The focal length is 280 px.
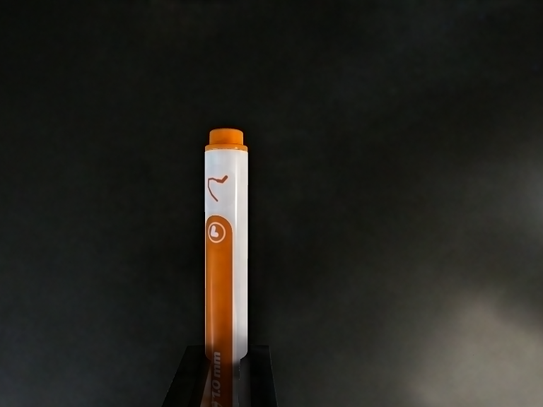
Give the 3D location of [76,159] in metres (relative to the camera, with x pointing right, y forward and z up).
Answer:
(-0.064, 0.086, 0.014)

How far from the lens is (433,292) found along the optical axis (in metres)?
0.097

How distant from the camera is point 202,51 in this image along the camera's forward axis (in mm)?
88

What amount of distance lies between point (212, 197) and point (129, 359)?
6.9 centimetres

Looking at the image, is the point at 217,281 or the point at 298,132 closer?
the point at 217,281

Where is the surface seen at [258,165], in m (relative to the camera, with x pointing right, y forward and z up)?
(-0.005, 0.091, 0.012)

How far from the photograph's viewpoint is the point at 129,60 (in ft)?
0.284

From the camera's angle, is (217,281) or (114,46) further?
(114,46)

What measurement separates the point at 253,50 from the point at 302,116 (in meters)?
0.026

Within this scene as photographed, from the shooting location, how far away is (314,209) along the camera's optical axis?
0.304 ft

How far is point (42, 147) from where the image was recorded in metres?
0.085

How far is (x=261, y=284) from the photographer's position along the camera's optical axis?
92mm

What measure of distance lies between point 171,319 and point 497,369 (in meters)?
0.108

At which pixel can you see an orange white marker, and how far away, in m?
(218, 322), 0.063 m

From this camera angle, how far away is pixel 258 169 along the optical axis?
0.091 m

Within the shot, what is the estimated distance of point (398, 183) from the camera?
3.72 inches

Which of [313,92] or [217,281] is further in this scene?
[313,92]

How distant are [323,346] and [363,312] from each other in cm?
1.7
